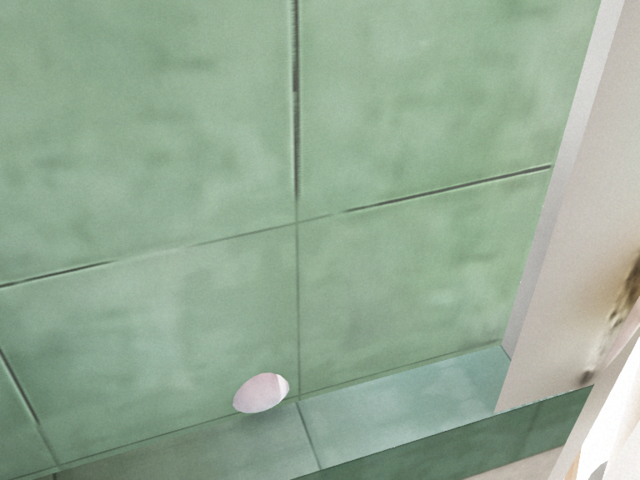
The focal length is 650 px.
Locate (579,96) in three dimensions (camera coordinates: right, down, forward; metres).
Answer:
(0.175, -0.097, 0.440)

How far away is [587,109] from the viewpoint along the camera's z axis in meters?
0.436

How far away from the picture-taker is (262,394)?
0.544m

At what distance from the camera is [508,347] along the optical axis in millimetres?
617

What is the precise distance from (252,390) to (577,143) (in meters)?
0.315

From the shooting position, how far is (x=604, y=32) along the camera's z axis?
0.404 m

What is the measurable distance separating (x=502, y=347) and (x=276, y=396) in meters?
0.227

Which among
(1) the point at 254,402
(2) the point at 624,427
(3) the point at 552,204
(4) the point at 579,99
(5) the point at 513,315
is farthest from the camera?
(2) the point at 624,427

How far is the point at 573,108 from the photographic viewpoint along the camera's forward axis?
449mm

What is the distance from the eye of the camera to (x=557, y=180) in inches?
19.10

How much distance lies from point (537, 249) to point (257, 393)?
0.259 m

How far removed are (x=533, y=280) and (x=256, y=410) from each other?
259 mm

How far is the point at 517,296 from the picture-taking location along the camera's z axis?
580 millimetres

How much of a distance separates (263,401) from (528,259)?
25.3 centimetres

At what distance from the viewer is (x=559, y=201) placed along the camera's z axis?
48.9 centimetres

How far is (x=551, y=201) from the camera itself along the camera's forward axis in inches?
19.66

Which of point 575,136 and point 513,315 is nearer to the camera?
point 575,136

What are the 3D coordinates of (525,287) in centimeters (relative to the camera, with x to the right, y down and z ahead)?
(17.7, 4.1, 56.4)

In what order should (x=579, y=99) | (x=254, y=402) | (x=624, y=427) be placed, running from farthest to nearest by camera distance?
(x=624, y=427)
(x=254, y=402)
(x=579, y=99)

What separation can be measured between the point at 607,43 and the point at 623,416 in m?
0.801

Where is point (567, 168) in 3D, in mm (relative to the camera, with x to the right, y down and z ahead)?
(178, -51, 471)

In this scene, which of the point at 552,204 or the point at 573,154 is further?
the point at 552,204

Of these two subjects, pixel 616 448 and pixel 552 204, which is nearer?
pixel 552 204
